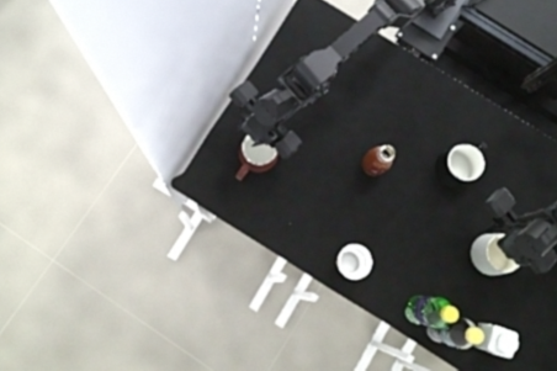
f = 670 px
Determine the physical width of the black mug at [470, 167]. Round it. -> I'd say 0.1m.
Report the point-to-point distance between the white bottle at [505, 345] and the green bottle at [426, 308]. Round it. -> 0.2m or so.
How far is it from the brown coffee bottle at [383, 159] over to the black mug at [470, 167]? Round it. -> I'd say 0.3m.
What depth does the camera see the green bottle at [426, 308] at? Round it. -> 1.4m, roughly.
